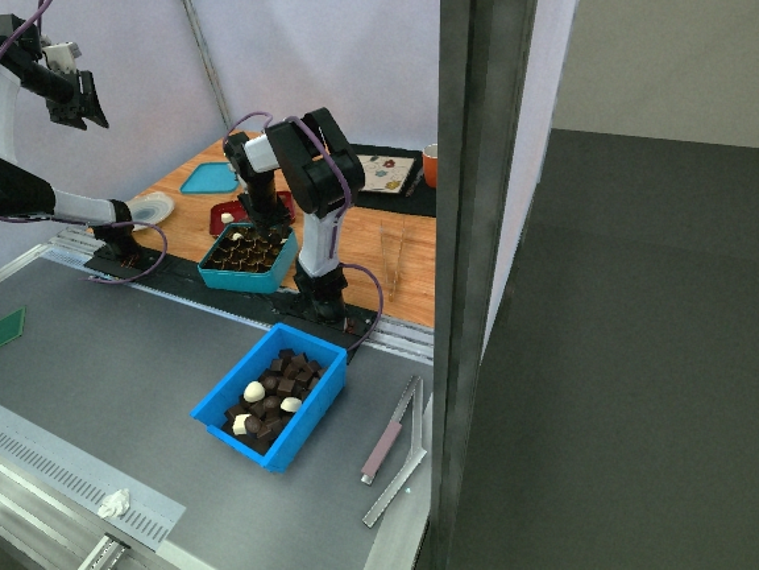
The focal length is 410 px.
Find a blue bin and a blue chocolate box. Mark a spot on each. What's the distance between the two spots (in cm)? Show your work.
Blue bin: pixel (274, 462), depth ≈ 58.5 cm
Blue chocolate box: pixel (282, 260), depth ≈ 96.3 cm
Difference in the image plane ≈ 32.1 cm
Depth difference = 96.3 − 58.5 = 37.8 cm
Straight-line distance = √(difference in the image plane² + depth difference²) = √(32.1² + 37.8²) = 49.6 cm
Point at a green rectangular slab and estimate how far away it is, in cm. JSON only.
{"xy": [15, 325], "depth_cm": 92.5}
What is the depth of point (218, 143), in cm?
156.0
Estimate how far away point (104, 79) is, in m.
1.214
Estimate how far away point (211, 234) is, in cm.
111.1
